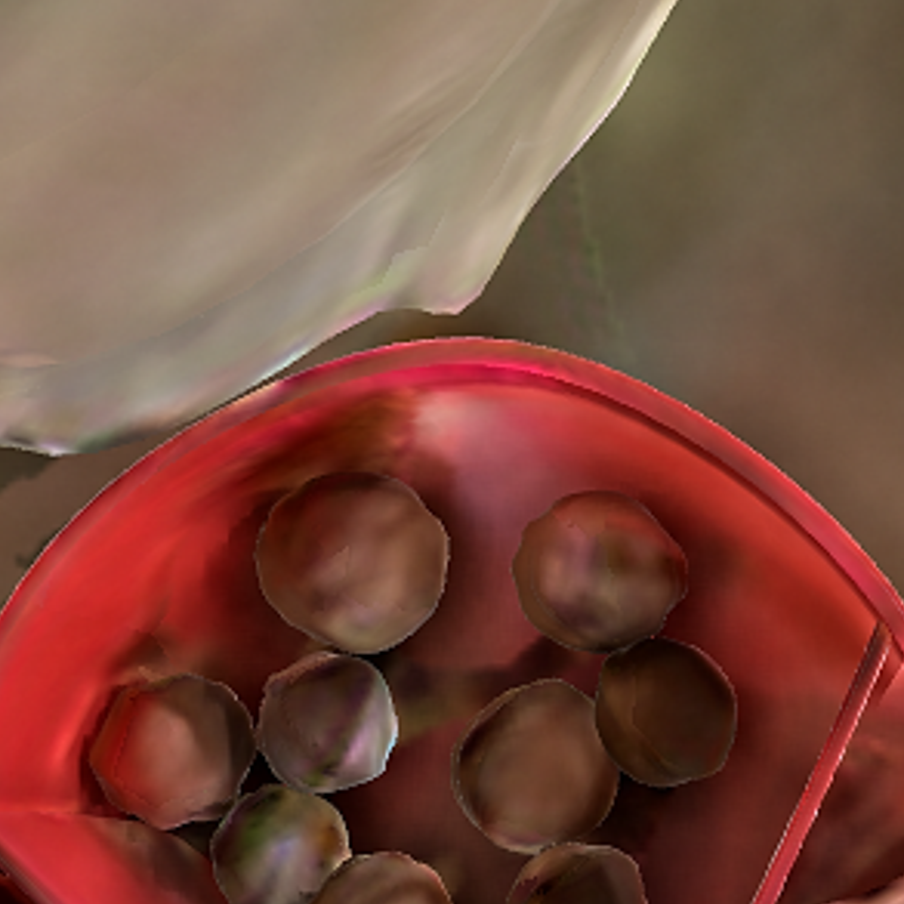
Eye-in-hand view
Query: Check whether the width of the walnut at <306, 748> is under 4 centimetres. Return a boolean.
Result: true
